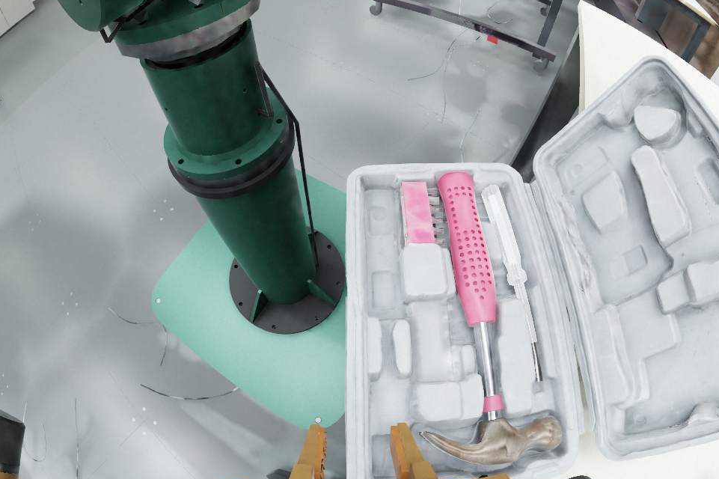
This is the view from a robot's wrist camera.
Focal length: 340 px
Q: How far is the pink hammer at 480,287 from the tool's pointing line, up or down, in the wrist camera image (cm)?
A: Up: 6.4 cm.
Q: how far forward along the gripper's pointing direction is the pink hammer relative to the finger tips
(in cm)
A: Around 3.6 cm.
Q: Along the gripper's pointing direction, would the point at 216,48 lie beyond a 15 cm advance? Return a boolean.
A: False
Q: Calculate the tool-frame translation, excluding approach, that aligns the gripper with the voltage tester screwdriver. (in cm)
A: Right: 9.3 cm, up: 8.4 cm.
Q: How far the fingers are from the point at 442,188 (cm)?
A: Around 15.5 cm.
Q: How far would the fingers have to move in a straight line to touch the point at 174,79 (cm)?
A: Around 25.7 cm.
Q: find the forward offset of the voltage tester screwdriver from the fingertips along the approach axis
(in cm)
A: Around 5.0 cm.
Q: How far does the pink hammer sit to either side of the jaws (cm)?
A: Right: 6.7 cm.
